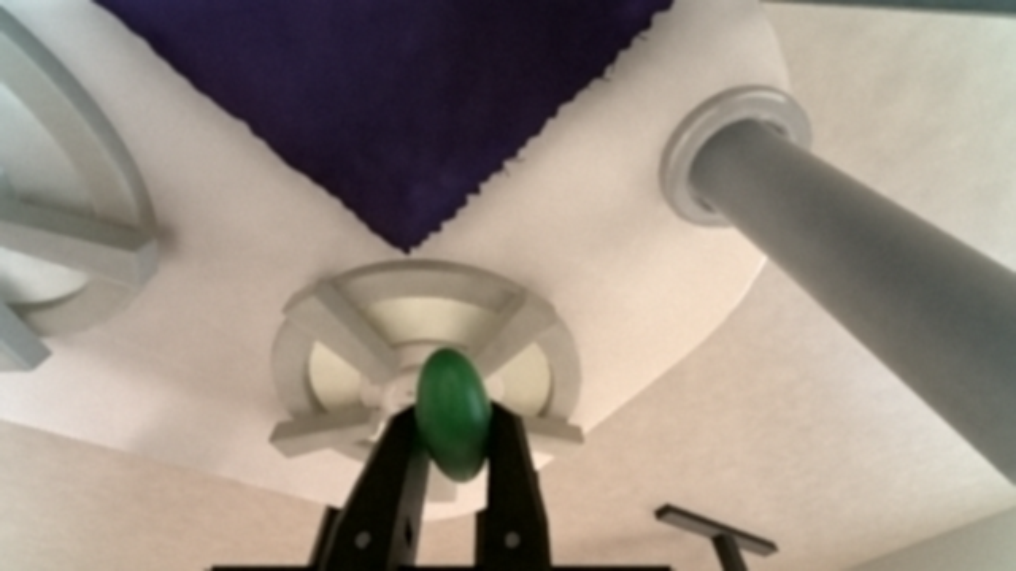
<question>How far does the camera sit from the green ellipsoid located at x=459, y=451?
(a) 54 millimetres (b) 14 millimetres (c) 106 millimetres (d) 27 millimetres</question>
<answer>(c) 106 millimetres</answer>
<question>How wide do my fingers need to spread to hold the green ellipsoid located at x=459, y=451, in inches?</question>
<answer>0.7 inches</answer>
